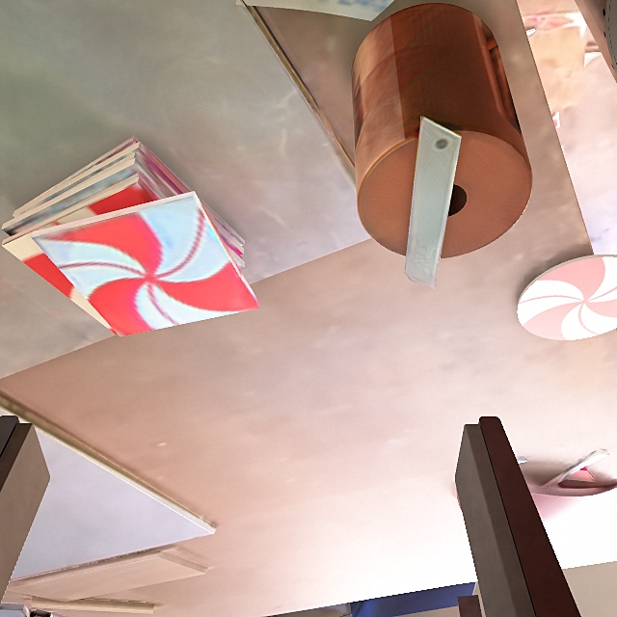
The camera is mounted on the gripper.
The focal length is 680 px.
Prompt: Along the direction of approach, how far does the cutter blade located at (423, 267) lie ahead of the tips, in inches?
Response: 7.4

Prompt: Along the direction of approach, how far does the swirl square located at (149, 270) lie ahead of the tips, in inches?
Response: 9.5

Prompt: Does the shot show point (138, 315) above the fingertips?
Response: yes

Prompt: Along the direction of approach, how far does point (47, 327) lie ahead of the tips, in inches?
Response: 12.2

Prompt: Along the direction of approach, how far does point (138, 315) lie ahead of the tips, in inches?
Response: 10.0

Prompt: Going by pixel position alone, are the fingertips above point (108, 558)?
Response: yes

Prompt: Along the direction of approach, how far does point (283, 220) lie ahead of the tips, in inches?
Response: 11.1

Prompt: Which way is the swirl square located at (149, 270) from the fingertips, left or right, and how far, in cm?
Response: 8.2 left

